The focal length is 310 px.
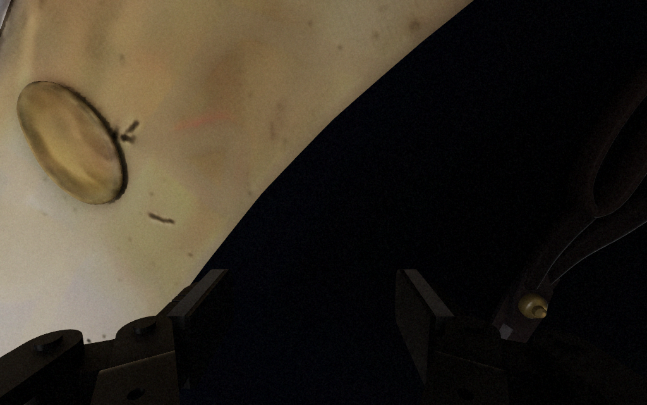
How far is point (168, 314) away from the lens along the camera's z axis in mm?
84

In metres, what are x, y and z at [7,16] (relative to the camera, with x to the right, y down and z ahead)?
(-0.175, -0.103, 0.171)

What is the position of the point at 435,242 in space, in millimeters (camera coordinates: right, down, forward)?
(71, 25, 196)

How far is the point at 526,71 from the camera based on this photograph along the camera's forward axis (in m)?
0.17

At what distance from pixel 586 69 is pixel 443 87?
7.9cm

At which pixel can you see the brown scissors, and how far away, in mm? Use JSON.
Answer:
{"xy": [541, 271], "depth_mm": 183}

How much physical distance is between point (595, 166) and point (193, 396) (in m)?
0.29

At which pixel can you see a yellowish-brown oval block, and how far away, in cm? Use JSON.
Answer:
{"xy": [98, 174], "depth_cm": 18.4}

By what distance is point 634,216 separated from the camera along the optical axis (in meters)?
0.17

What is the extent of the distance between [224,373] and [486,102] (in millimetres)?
246

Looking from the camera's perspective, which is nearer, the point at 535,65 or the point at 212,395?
the point at 535,65

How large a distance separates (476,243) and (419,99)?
97 millimetres

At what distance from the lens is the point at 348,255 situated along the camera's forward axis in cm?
19.8

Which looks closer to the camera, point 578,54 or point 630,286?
point 578,54

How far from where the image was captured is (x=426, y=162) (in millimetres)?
185

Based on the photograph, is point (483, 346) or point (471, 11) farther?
point (471, 11)

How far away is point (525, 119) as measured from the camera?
0.585ft

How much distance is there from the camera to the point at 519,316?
19.3 cm

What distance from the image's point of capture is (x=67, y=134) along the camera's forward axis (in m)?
0.18
